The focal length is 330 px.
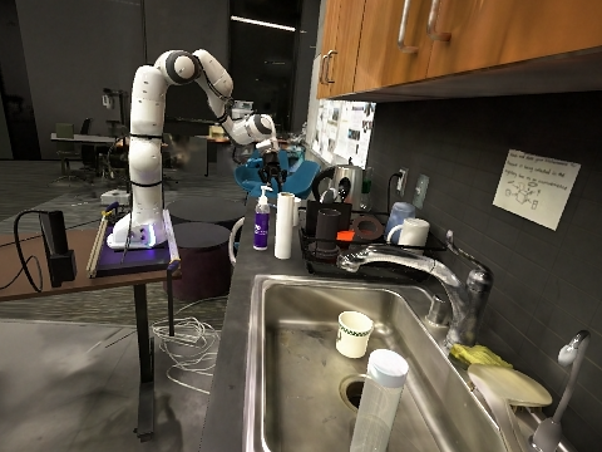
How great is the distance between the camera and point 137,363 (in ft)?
5.395

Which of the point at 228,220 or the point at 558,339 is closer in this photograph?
the point at 558,339

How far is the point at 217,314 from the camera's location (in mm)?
2135

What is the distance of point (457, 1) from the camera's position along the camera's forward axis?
0.473 m

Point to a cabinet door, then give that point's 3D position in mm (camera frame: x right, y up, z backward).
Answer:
(346, 59), at (137, 528, -1063)

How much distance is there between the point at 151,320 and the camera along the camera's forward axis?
6.502 ft

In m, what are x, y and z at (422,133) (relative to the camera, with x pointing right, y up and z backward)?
(0.409, 0.320, -1.192)

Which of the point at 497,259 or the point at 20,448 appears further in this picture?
the point at 20,448

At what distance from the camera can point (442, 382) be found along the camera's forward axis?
2.299 ft

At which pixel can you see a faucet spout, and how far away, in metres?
(348, 261), 0.660 metres

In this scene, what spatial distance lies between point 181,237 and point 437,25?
6.759ft

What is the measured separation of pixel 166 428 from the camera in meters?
1.339

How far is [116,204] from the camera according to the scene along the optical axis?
142.0 cm

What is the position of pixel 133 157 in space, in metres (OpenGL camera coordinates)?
(-0.563, 0.229, -1.034)

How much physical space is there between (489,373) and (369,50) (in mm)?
752

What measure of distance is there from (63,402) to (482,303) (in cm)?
171.7

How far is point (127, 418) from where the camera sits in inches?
53.18

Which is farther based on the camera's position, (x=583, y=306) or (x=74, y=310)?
(x=74, y=310)

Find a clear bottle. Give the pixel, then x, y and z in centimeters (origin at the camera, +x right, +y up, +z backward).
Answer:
(381, 413), at (12.1, -29.1, -52.5)

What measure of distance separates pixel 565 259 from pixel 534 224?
93 millimetres
